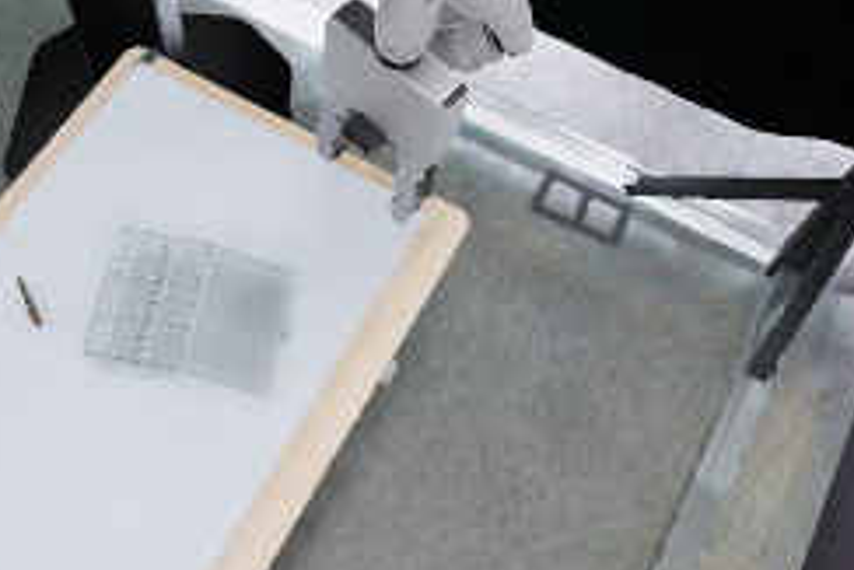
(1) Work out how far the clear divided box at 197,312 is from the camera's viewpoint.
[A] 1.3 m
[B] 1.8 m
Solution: [A]
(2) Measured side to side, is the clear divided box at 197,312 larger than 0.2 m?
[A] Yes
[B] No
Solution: [A]
